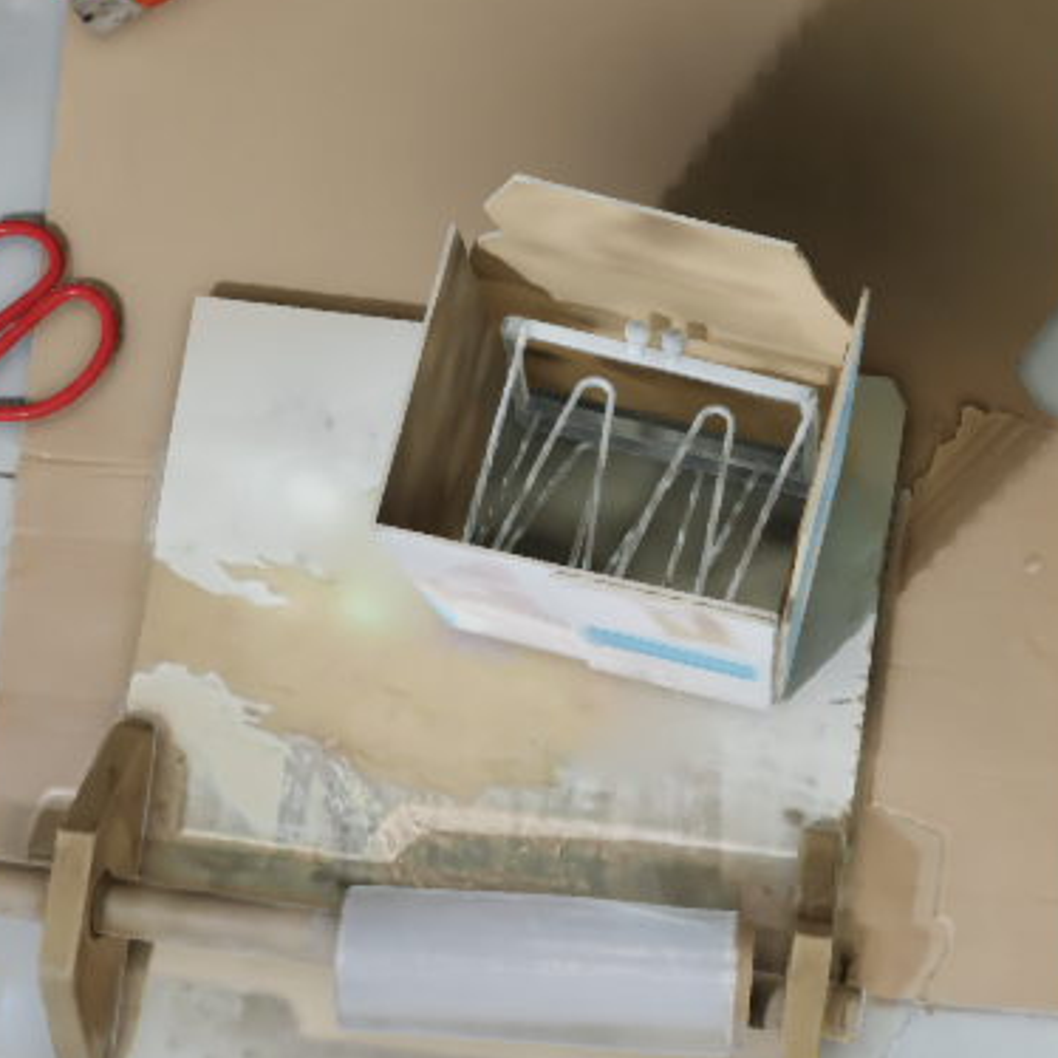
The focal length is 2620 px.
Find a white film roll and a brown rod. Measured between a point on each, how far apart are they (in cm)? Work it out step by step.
White film roll: at (476, 957), depth ≈ 134.0 cm
Brown rod: at (111, 900), depth ≈ 137.2 cm
Gap across the image ≈ 19.6 cm
Depth gap = 137.2 - 134.0 = 3.2 cm
Total distance = √(gap across the image² + depth gap²) = √(19.6² + 3.2²) = 19.9 cm
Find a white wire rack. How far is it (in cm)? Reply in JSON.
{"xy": [643, 437], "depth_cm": 140.7}
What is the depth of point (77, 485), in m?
1.48
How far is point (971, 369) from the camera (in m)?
1.48
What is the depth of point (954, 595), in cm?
146.1
